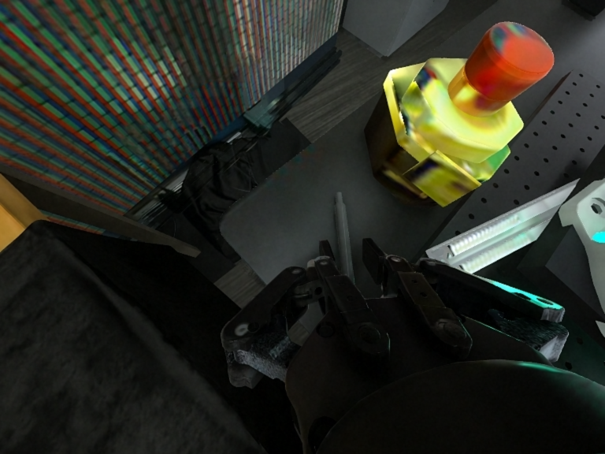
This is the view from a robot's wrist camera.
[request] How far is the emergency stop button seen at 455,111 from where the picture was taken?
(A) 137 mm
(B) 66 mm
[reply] (A)
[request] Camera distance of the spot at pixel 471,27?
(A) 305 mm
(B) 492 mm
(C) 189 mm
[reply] (A)
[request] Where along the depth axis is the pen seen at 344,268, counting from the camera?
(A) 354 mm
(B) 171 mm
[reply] (B)
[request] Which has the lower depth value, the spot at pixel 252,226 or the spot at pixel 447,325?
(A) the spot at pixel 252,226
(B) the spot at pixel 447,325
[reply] (B)
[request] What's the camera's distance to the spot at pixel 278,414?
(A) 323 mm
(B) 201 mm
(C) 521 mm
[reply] (B)
